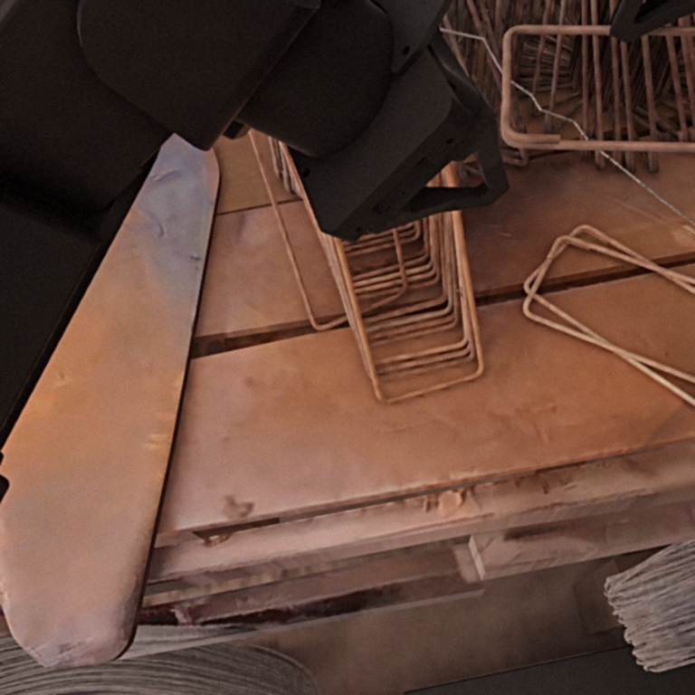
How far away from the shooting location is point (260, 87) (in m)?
0.193

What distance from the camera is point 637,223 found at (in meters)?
0.631

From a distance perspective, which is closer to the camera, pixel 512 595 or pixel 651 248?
pixel 651 248

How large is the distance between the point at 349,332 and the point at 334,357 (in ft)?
0.097

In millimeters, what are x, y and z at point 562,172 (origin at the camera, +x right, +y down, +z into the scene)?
(228, -186, 672)

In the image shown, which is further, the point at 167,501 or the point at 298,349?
the point at 298,349

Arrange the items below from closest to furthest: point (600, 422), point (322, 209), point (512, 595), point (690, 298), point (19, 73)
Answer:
1. point (19, 73)
2. point (322, 209)
3. point (600, 422)
4. point (690, 298)
5. point (512, 595)

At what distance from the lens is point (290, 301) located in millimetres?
637

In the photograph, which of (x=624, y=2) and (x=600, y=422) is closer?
(x=624, y=2)

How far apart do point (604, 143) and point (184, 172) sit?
492 mm

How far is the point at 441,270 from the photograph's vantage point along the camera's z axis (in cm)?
61.0

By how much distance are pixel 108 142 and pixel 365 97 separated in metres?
0.084

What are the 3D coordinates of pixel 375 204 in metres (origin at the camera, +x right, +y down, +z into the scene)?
(0.010, -0.050, 0.221)

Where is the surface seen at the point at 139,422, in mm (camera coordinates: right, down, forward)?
(-187, 67, 571)

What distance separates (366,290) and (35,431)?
0.337 m

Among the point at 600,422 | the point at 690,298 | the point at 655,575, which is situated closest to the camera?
the point at 600,422

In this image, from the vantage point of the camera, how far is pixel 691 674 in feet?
3.565

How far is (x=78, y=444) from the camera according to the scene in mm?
570

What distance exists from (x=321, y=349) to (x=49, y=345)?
39.0cm

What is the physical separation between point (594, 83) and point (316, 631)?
1.229 meters

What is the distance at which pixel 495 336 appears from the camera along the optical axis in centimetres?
59.2

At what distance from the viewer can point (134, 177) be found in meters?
0.207

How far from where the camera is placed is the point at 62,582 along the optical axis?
51.0cm
